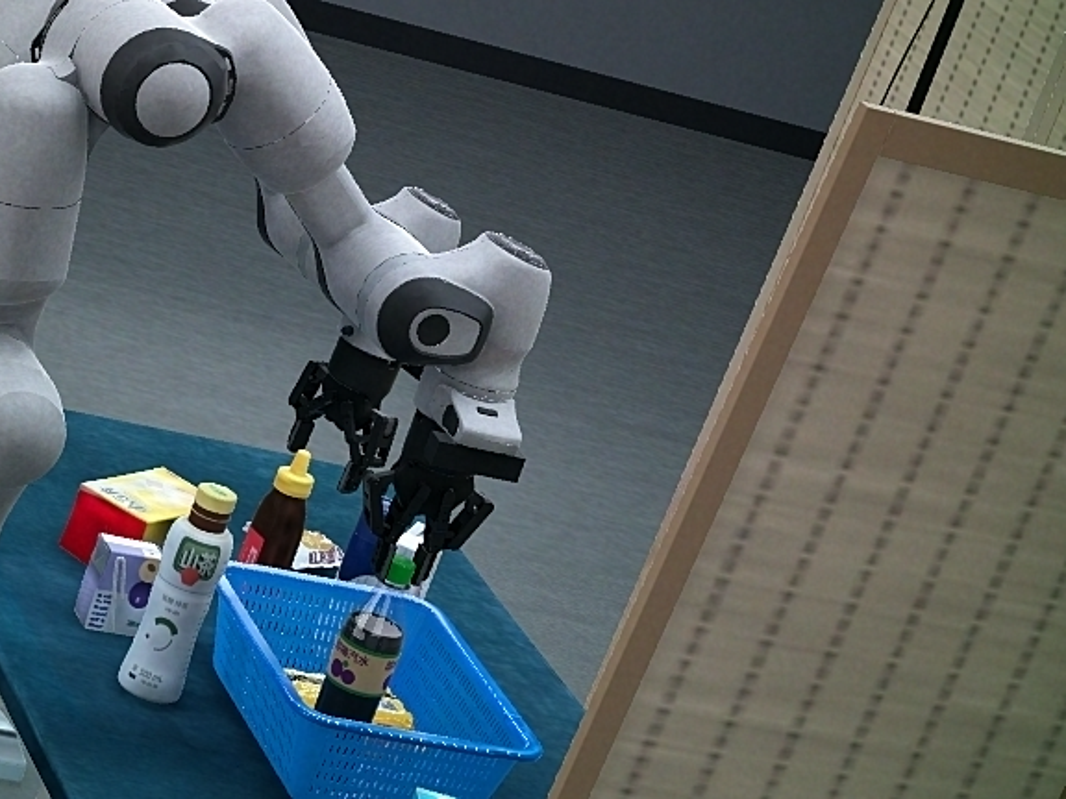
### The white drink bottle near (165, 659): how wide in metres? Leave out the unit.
0.06

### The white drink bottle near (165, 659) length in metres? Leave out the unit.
0.20

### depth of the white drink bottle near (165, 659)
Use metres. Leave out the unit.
3.93

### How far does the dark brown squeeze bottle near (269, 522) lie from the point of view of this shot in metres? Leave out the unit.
4.23

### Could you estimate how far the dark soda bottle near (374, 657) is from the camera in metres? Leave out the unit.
3.82

